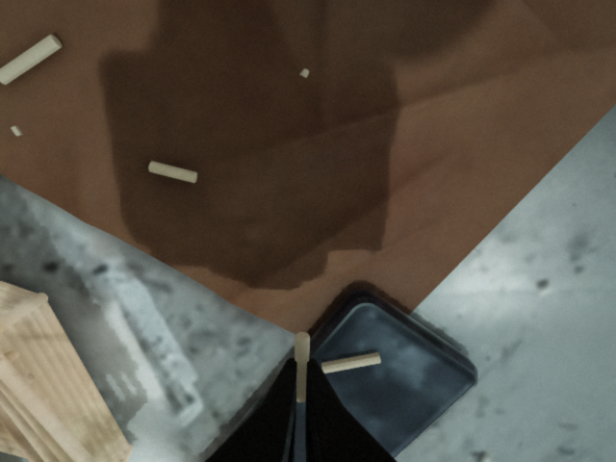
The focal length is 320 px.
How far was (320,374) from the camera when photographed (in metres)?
0.093

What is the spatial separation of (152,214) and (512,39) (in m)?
0.156

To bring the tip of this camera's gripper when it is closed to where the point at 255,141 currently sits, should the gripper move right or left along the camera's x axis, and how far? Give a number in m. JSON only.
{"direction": "left", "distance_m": 0.018}

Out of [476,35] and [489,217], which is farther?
[489,217]

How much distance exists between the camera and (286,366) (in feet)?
0.324

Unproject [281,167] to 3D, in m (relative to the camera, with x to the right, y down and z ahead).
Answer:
(-0.011, -0.025, 0.127)

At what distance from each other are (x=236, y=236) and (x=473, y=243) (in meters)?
0.106

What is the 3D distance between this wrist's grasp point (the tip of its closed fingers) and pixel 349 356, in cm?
4.4

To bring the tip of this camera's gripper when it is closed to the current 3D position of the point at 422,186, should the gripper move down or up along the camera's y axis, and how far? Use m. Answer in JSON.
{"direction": "up", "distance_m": 0.068}

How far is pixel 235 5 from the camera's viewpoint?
0.352 feet

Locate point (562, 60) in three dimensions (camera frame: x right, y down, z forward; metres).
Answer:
(0.094, -0.063, 0.117)

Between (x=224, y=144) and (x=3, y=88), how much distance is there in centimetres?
8.4

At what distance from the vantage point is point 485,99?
121 millimetres

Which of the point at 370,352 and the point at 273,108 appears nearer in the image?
the point at 273,108

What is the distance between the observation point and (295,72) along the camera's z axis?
116mm

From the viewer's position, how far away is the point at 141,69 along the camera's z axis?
118 mm

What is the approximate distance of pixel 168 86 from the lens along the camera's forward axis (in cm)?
12.0

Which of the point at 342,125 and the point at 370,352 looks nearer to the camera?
the point at 342,125

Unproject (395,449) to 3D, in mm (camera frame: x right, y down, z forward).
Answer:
(46, 116, 167)

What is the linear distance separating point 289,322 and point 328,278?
30 mm

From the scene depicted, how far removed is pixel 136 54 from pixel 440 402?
203 mm

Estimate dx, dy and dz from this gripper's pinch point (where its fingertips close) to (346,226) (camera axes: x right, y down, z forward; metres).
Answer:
(0.018, -0.051, 0.020)

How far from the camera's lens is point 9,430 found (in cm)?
11.9

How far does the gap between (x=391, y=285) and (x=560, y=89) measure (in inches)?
4.07

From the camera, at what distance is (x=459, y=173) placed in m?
0.130
